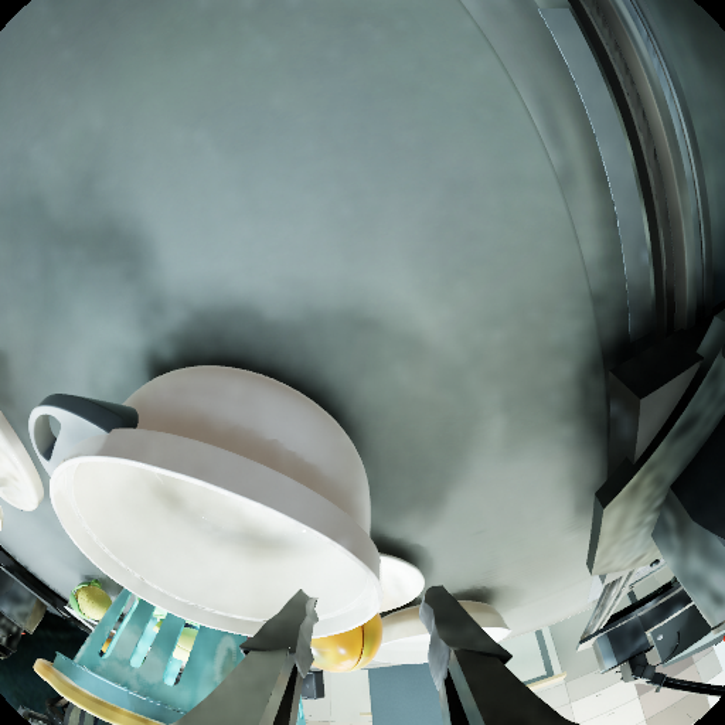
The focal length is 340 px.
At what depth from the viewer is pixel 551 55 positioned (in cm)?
6.4

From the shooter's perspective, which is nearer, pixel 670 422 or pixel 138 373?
pixel 670 422

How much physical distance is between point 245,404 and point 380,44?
11.1 cm

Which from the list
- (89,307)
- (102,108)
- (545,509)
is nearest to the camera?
(102,108)

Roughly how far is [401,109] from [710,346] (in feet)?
0.42

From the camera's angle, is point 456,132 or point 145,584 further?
point 145,584

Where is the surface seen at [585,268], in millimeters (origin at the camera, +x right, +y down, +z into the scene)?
(78, -33, 97)

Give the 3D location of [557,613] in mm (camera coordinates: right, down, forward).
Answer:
(225, 290, 268)

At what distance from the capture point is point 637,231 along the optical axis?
0.291 feet

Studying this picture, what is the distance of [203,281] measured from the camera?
9.9cm

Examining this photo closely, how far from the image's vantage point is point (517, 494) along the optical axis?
0.15 meters

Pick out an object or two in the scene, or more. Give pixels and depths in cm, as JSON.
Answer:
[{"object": "round pot", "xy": [230, 493], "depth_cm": 6.0}, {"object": "round orange toy", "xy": [371, 643], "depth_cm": 14.4}]

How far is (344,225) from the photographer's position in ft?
0.30

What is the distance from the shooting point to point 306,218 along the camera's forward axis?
9.1cm

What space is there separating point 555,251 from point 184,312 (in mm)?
126

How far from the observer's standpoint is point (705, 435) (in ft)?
0.28

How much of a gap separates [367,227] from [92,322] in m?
0.11

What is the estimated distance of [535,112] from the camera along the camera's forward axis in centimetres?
7.5
